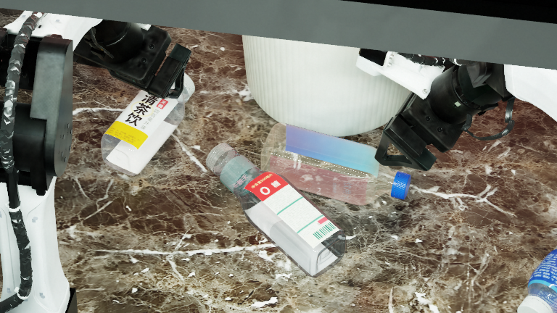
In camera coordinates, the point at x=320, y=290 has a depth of 186 cm.
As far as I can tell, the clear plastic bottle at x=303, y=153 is 191 cm from the camera.
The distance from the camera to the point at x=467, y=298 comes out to 185 cm.
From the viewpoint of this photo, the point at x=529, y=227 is 192 cm away.
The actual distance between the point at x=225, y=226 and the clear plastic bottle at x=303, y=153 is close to 13 cm.
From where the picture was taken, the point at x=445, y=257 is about 189 cm away.
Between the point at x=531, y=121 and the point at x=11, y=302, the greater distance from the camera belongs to the point at x=531, y=121.
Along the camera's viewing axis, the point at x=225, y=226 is 192 cm out.
